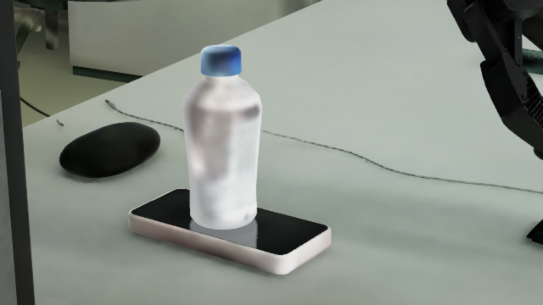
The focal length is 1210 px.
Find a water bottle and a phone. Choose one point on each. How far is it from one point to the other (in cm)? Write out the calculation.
Water bottle: pixel (217, 186), depth ≈ 97.2 cm
Phone: pixel (287, 249), depth ≈ 95.2 cm
Difference across the image ≈ 7.4 cm
Depth difference = 97.2 − 95.2 = 2.0 cm
Distance = √(difference across the image² + depth difference²) = √(7.4² + 2.0²) = 7.7 cm
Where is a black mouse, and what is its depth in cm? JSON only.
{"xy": [103, 161], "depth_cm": 114.1}
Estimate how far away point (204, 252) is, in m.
0.98
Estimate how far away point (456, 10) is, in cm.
101.3
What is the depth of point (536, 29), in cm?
102.5
